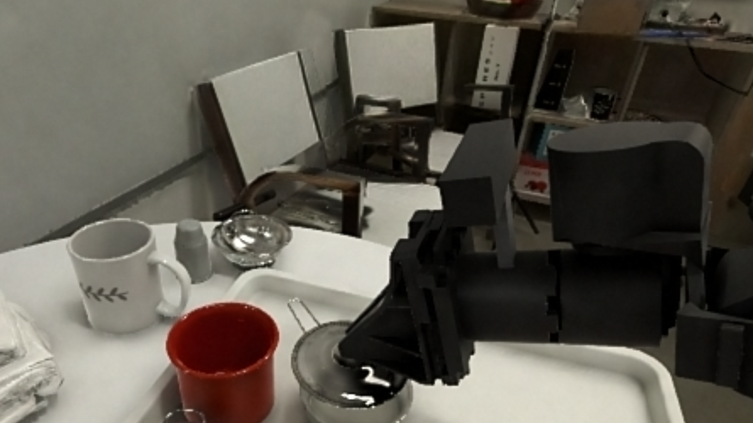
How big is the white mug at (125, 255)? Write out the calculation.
Physical span ≈ 12.1 cm
Opposite edges: (114, 218), (148, 326)
Span in the image = √((148 - 114)² + (326 - 218)²) = 113 px
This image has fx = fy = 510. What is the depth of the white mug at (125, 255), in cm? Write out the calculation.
Depth = focal length · physical span / span in the image = 510 · 12.1 / 113 = 54.6 cm
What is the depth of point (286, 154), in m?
1.499
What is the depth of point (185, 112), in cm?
125.7
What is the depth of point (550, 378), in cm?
51.1
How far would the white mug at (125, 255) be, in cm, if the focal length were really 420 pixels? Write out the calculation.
Depth = focal length · physical span / span in the image = 420 · 12.1 / 113 = 45.0 cm
